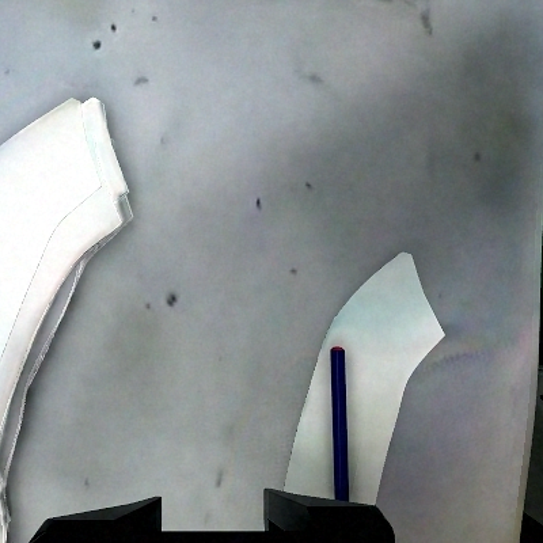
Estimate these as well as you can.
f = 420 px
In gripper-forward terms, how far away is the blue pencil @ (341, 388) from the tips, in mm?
48 mm
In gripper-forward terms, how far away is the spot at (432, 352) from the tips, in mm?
57 mm
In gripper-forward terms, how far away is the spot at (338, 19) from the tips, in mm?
58 mm
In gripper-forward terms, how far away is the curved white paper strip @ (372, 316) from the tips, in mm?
56 mm
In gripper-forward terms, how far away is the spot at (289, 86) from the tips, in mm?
58 mm
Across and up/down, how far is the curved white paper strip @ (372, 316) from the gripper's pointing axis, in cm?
8.7 cm to the right, then 7.5 cm up
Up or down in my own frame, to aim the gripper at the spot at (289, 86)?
up
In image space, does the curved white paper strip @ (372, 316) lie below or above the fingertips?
above
